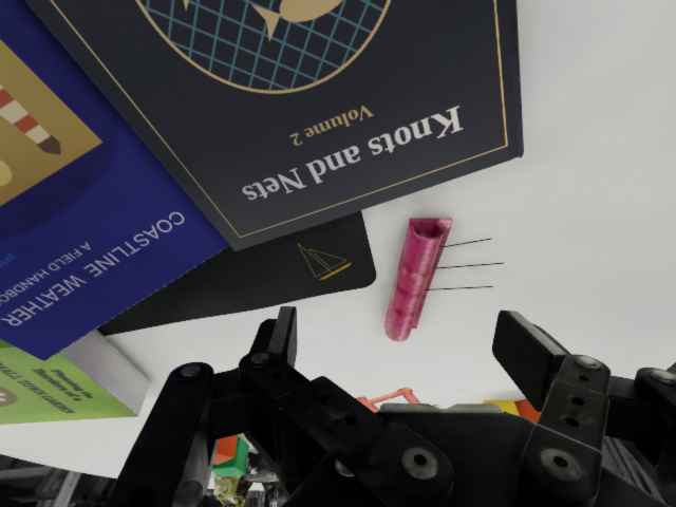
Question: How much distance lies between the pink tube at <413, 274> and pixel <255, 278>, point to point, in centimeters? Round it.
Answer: Around 16 centimeters, point to point.

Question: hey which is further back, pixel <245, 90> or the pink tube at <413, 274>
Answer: The pink tube at <413, 274>, it's more distant.

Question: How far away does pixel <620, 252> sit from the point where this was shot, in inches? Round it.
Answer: It's about 14 inches away.

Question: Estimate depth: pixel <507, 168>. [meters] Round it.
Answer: Close to 0.29 meters.

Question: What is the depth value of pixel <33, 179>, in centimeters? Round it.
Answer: About 21 centimeters from the camera.

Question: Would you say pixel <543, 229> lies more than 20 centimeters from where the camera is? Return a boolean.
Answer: True

